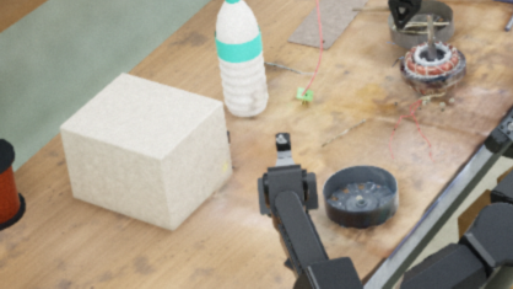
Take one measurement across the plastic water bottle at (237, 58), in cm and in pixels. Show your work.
Physical size: about 8.5 cm
Opposite edges: (219, 61), (262, 55)
Size in the image = sqrt((262 - 219)^2 + (61 - 55)^2) = 43 px
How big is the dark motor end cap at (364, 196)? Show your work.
Physical size: about 13.8 cm
Opposite edges: (324, 201), (398, 193)
Size in the image = sqrt((398 - 324)^2 + (201 - 193)^2) = 74 px
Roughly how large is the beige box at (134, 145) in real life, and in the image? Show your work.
Physical size: about 33.2 cm
Opposite edges: (65, 122), (228, 177)
Size in the image = sqrt((228 - 65)^2 + (177 - 122)^2) = 172 px
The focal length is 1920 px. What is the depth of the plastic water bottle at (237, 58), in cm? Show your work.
Distance = focal length * physical size / size in the image = 1920 * 8.5 / 43 = 379.5 cm
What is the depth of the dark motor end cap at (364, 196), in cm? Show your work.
Distance = focal length * physical size / size in the image = 1920 * 13.8 / 74 = 358.1 cm
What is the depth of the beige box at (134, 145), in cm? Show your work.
Distance = focal length * physical size / size in the image = 1920 * 33.2 / 172 = 370.6 cm
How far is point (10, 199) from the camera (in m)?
3.629
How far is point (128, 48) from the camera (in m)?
4.187
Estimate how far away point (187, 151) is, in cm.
356.6
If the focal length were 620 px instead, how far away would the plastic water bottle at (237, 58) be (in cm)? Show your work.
Distance = focal length * physical size / size in the image = 620 * 8.5 / 43 = 122.6 cm
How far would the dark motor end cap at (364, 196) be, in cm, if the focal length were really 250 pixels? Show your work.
Distance = focal length * physical size / size in the image = 250 * 13.8 / 74 = 46.6 cm
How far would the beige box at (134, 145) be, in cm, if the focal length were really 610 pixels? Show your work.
Distance = focal length * physical size / size in the image = 610 * 33.2 / 172 = 117.7 cm
